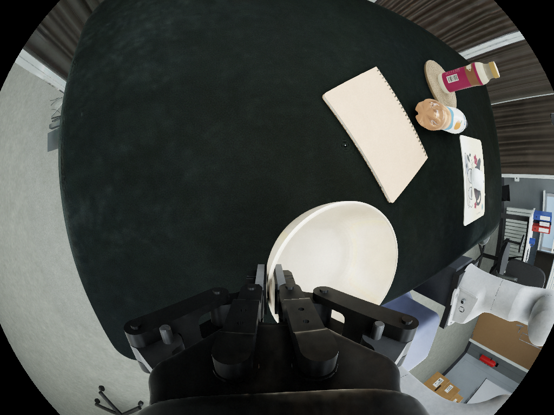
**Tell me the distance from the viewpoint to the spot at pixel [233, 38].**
Approximately 0.241 meters.

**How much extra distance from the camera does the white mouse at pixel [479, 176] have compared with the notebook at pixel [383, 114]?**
Approximately 0.090 meters.

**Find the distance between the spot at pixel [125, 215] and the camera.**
Approximately 0.230 meters.

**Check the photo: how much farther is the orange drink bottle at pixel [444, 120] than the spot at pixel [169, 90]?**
Approximately 0.060 meters.

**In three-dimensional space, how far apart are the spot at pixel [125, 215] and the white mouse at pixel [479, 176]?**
Approximately 0.825 meters.

